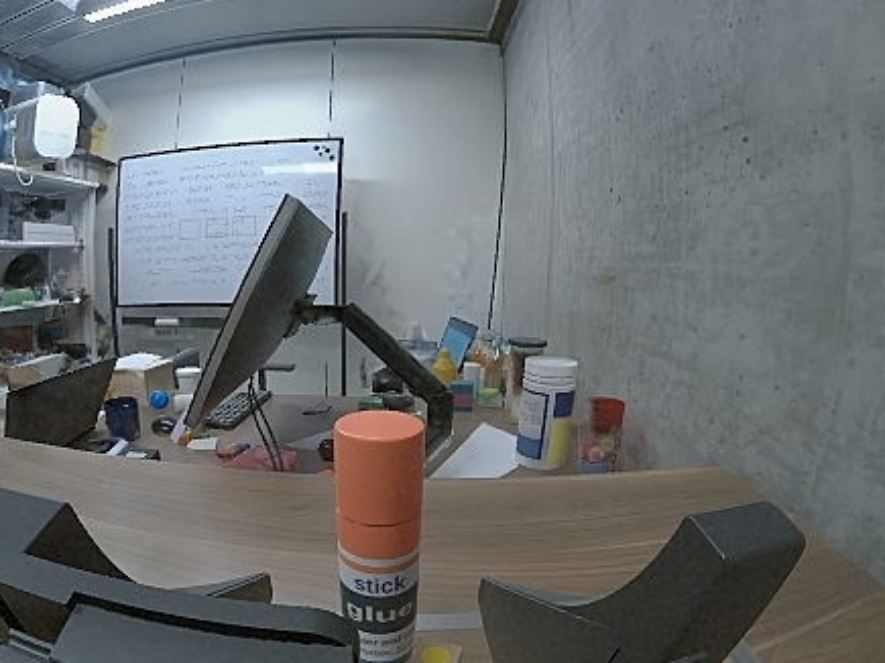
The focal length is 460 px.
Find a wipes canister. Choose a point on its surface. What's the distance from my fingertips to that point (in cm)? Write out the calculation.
Where the fingertips would meet: at (375, 587), depth ≈ 14.7 cm
Wipes canister: at (538, 395), depth ≈ 82.4 cm
Forward = object depth − fingertip depth = 82.4 − 14.7 = 67.7 cm
Right of the fingertips ≈ 27.5 cm
Down from the fingertips ≈ -0.4 cm
Straight-line distance = √(forward² + right² + down²) = √(67.7² + 27.5² + (-0.4)²) = 73.1 cm
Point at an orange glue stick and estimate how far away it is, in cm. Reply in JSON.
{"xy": [381, 578], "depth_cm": 12.4}
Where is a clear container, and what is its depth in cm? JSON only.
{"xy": [605, 448], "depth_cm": 76.8}
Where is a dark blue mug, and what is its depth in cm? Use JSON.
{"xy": [121, 426], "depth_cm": 87.6}
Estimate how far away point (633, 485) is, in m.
0.52
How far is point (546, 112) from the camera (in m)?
1.50
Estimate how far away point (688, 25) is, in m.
0.56
